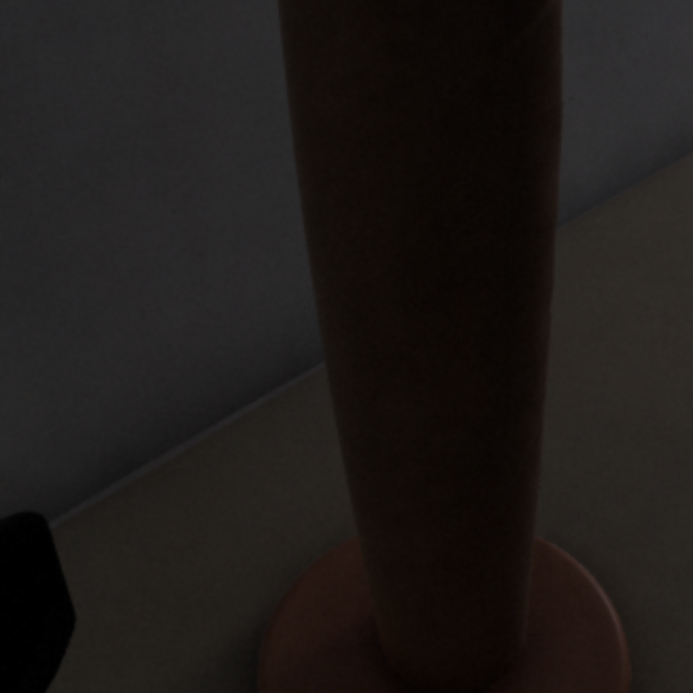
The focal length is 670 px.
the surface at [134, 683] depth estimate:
9 in
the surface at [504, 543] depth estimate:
6 in
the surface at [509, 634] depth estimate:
7 in
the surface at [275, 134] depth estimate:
12 in
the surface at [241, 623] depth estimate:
10 in
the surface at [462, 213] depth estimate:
4 in
